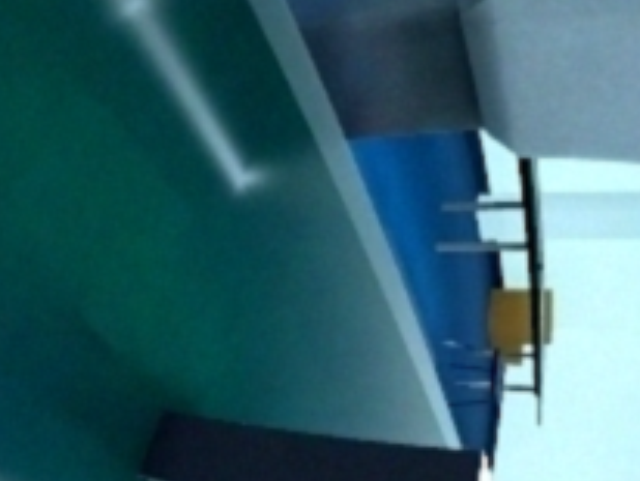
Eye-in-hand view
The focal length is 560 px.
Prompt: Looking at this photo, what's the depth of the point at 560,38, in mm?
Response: 254mm

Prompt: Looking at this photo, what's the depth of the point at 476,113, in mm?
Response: 332mm

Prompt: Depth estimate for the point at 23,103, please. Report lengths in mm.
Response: 121mm

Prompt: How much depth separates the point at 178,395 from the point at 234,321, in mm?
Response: 33mm

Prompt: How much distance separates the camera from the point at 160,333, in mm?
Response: 167mm

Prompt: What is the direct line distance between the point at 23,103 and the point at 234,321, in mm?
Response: 114mm

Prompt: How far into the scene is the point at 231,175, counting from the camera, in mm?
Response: 207mm

